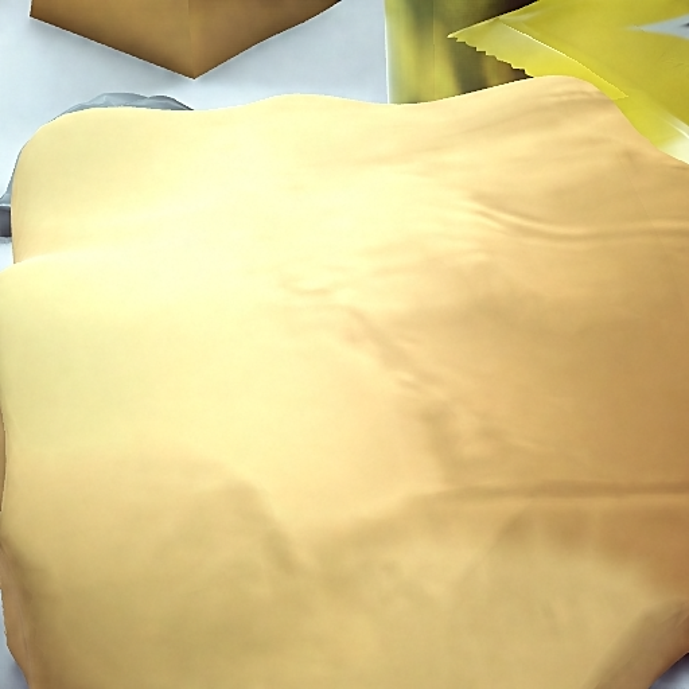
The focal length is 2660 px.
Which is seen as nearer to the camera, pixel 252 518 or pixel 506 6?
pixel 252 518

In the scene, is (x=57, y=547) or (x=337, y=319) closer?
(x=57, y=547)

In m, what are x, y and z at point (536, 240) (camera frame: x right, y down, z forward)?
(0.045, -0.024, 0.620)

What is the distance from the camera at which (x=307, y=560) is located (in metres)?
0.548

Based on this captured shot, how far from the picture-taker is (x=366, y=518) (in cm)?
55.8

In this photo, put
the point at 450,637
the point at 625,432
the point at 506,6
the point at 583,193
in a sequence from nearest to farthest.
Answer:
the point at 450,637 → the point at 625,432 → the point at 583,193 → the point at 506,6

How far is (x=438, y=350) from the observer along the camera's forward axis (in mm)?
590

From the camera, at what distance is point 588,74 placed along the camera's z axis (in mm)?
670

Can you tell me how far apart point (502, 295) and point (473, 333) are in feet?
0.040

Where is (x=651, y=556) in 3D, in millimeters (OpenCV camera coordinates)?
(65, 45, 562)

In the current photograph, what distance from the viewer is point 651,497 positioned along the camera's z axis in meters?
0.571

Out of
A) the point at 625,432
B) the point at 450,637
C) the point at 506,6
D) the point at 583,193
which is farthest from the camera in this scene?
the point at 506,6

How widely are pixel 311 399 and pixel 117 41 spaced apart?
0.264 metres

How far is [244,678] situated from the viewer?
531 mm

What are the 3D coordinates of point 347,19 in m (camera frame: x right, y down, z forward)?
(0.001, -0.101, 0.829)

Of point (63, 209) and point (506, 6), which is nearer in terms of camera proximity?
point (63, 209)

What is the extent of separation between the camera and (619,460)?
576 mm

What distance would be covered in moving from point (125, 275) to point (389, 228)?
6.4 centimetres

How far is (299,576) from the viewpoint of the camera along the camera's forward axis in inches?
21.48

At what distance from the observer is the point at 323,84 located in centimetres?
79.2

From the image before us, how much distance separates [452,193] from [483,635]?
129mm

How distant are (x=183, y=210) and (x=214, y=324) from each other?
0.185 feet

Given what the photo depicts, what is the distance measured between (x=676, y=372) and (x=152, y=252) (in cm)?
12.2
